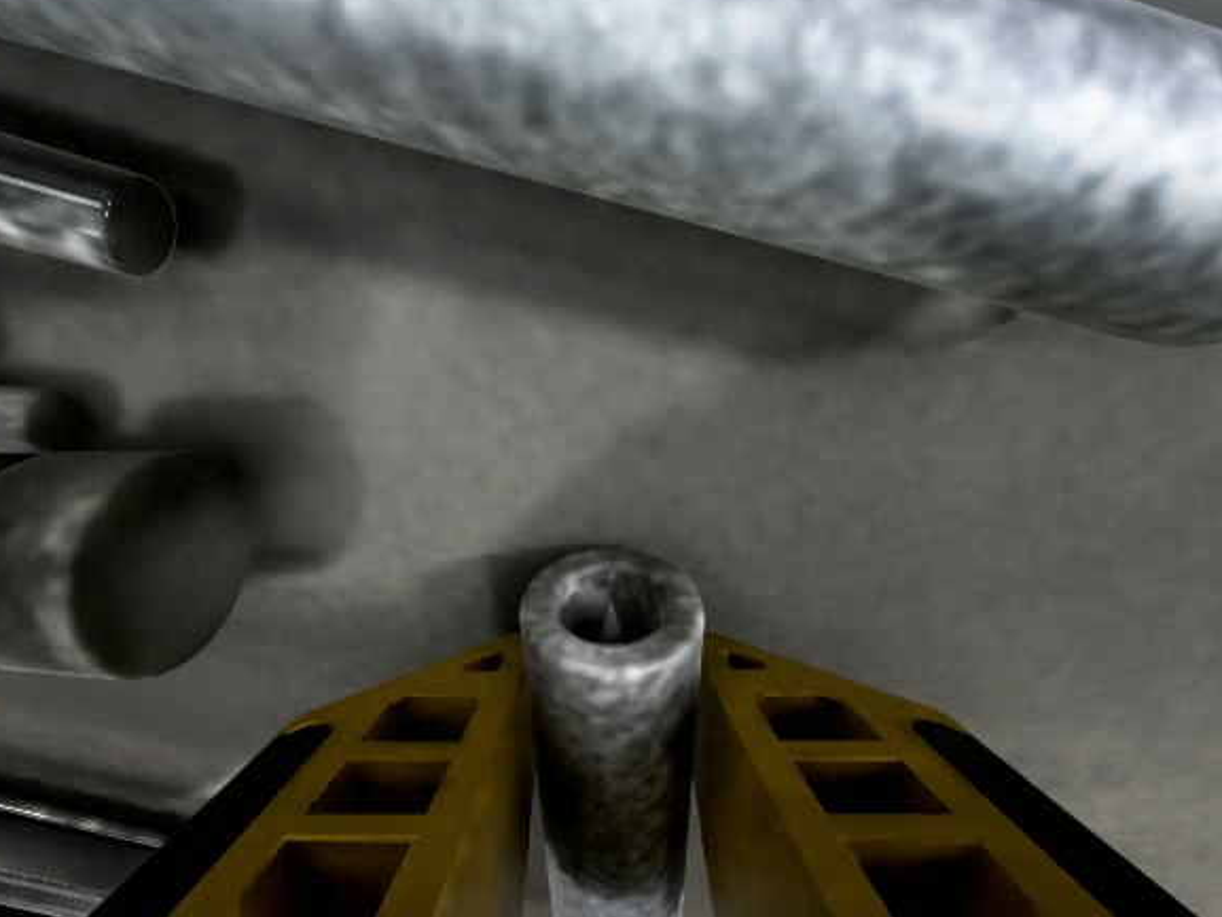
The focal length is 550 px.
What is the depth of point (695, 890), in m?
0.13
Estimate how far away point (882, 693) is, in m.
0.07
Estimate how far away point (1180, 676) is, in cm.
9.5
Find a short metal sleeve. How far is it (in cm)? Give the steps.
Pixel: (623, 879)
Edge pixels: (534, 749), (694, 749)
Apparent size = 694 - 534 = 160 px
Physical size ~ 2.2 cm
Distance = focal length * physical size / apparent size = 550 * 2.2 / 160 = 7.6 cm
